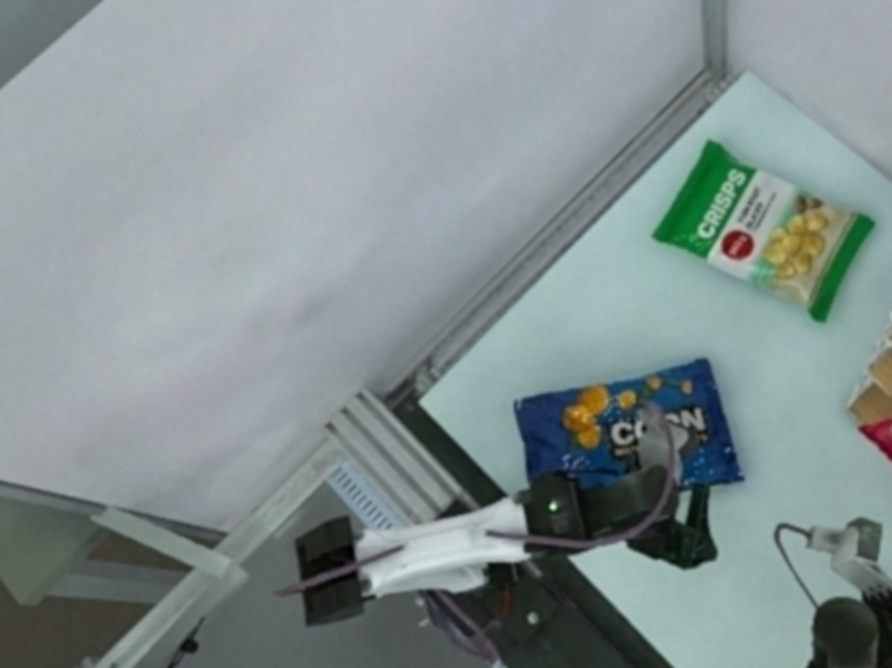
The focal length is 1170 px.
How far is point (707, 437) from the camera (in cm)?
157.0
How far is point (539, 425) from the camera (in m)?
1.569
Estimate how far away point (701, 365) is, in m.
1.620
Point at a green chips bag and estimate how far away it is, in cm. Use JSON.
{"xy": [771, 244], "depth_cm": 165.0}
